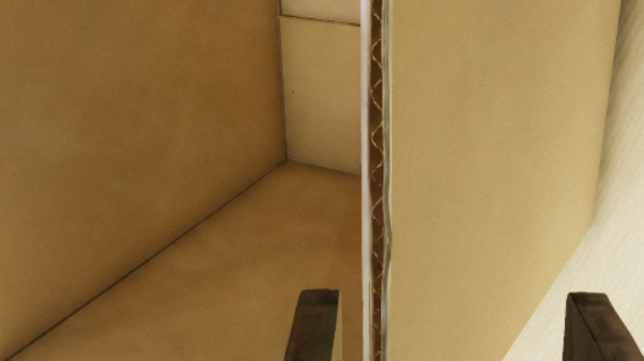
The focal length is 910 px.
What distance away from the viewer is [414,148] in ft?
0.88

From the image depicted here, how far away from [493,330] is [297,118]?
0.799 ft

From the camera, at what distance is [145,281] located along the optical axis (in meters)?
0.48

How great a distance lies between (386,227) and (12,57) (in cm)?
30.2

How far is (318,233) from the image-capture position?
20.37 inches

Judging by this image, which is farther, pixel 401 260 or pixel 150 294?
pixel 150 294

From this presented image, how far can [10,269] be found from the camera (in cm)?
42.0

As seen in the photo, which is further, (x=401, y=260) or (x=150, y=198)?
(x=150, y=198)

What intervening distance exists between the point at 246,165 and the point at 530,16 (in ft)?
0.88

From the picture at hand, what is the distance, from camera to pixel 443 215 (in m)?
0.30

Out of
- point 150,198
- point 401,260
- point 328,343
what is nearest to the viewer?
point 328,343

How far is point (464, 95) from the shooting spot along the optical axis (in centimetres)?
29.4

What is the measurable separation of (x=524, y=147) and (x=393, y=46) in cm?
13.9

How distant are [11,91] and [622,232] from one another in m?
0.33

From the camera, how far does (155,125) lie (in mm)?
485

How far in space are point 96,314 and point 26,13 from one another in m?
0.15

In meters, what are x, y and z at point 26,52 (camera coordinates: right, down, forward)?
(-0.127, -0.055, 0.401)

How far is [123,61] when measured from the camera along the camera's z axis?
0.45m

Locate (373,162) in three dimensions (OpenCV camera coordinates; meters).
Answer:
(0.008, -0.003, 0.136)

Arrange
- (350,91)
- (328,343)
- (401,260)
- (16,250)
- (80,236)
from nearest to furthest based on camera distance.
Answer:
(328,343), (401,260), (16,250), (80,236), (350,91)

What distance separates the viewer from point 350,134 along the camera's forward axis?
1.867 ft

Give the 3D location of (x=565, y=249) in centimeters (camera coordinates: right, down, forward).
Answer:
(12.6, 3.6, 46.5)

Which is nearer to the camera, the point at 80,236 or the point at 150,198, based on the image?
the point at 80,236
